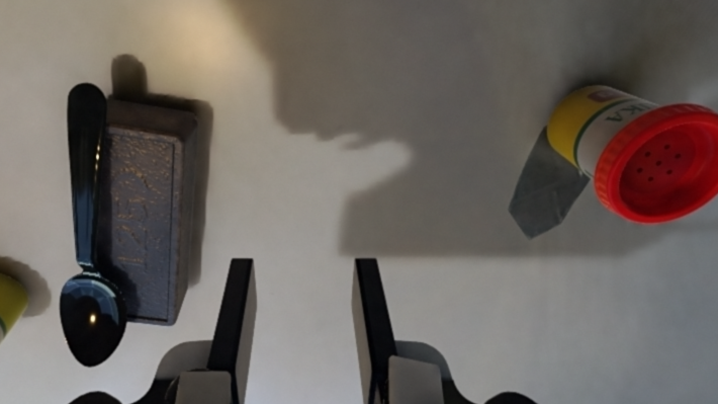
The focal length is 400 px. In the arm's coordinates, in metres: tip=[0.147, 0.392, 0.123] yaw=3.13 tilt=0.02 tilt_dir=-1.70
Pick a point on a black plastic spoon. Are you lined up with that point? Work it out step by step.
Black plastic spoon: at (81, 318)
Spot straight below the gripper: (304, 148)
Offset right in the image ≈ -0.124 m
Offset up in the image ≈ -0.087 m
Image right, in the arm's axes = (cos(yaw), sin(yaw)) = (cos(3.13), sin(3.13)) = (-1.000, 0.012)
Image up, in the arm's axes = (-sin(yaw), cos(yaw)) = (-0.012, -1.000)
Move = offset right × image right + offset up × image up = -0.124 × (-1.000, 0.012) + (-0.087) × (-0.012, -1.000) = (0.125, 0.086) m
Target = tip + move = (0.147, 0.392) + (0.125, 0.086) = (0.272, 0.478) m
Distance to move = √(0.125² + 0.086²) = 0.152 m
Lined up (within 0.02 m)? 0.152 ≥ 0.02, so no
